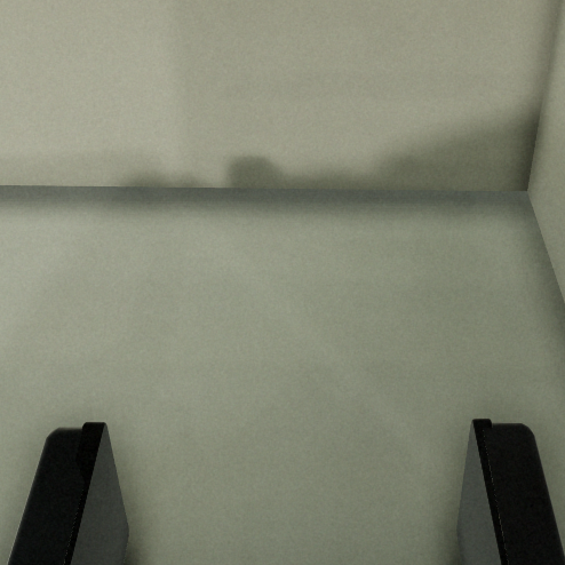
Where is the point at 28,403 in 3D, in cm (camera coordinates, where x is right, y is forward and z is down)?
(-3.9, 14.6, 1.8)

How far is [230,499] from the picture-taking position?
5.17 inches

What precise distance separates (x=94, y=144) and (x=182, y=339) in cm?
4.7

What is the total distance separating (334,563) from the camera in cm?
12.3

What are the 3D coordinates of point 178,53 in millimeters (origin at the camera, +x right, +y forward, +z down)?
(-19, 169, -41)

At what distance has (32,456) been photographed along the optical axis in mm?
138

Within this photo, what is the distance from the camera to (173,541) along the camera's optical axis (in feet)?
0.41

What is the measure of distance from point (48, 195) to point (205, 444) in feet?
0.25

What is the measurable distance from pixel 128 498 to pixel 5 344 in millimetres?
40

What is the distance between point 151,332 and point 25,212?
0.151ft

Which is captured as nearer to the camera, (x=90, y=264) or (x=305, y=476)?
(x=305, y=476)

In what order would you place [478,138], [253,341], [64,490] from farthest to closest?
[478,138] → [253,341] → [64,490]

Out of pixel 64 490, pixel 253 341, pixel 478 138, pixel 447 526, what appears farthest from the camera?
pixel 478 138

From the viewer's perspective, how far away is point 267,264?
0.568 ft

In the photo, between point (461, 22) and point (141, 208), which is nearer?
point (461, 22)

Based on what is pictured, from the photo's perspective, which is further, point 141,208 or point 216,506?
point 141,208

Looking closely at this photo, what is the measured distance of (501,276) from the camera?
17.0 centimetres

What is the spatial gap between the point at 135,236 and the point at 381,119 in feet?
0.17

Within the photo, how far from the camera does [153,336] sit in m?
0.16

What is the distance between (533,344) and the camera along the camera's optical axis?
155 millimetres

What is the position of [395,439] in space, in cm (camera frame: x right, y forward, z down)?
(1.7, 14.0, 2.3)

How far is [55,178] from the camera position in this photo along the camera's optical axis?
7.33 inches

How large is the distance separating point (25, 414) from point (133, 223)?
5.1cm
